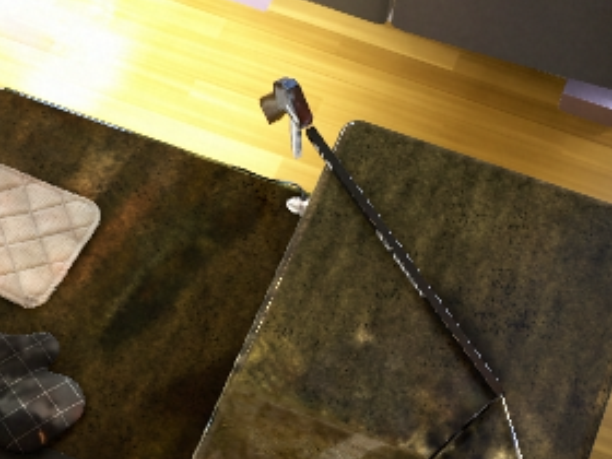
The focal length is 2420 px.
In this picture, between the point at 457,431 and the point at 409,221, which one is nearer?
the point at 457,431

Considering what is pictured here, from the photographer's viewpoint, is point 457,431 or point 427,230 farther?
point 427,230

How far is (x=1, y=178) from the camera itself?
12.004ft

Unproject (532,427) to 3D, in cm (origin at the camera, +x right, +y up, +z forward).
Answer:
(30.6, -26.8, 330.0)

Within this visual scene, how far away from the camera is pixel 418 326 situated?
3377 mm

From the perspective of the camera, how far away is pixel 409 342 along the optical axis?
132.34 inches

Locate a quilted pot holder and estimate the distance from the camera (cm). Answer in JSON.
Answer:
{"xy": [14, 256], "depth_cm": 358.3}

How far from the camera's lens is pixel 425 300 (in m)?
3.395

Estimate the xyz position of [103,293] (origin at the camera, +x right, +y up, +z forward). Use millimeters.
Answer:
(-299, -95, 3568)

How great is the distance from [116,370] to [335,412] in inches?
14.88

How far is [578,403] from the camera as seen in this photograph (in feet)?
10.913

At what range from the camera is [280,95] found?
140.00 inches

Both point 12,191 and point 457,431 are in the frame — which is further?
point 12,191

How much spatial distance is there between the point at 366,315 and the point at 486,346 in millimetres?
172

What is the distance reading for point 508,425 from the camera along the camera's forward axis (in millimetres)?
3291

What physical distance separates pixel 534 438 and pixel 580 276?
0.905 ft

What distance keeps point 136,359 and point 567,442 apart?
0.645 meters

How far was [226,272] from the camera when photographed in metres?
3.604
